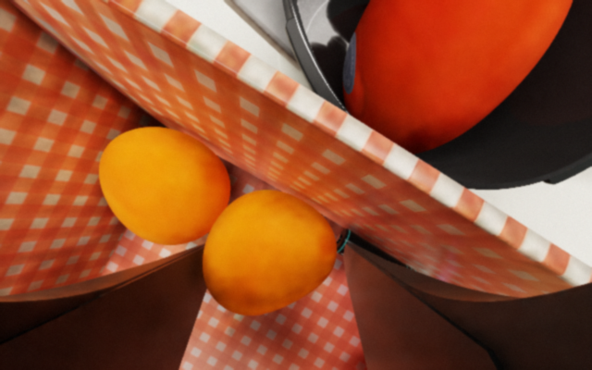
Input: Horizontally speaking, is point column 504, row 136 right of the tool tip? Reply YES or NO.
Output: YES.
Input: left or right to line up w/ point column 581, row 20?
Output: Right.
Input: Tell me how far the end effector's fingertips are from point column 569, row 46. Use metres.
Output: 0.142 m.
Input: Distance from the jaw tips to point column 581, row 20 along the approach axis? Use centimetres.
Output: 3.1 cm.
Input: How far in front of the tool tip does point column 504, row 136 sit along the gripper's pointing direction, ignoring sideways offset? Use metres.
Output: 0.012 m.
